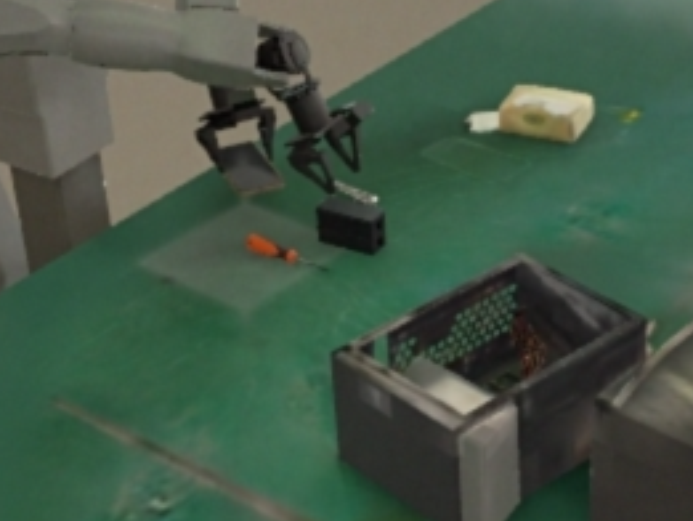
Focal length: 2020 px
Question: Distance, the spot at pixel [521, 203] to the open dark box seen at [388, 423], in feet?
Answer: 2.6 ft

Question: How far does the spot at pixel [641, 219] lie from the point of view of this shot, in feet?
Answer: 10.6 ft

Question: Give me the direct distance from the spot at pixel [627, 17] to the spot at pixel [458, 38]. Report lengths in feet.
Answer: 1.1 ft

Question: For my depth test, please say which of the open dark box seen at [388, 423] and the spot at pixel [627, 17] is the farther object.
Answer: The spot at pixel [627, 17]

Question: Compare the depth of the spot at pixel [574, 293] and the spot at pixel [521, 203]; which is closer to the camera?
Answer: The spot at pixel [574, 293]

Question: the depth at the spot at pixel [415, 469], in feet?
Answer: 8.5 ft

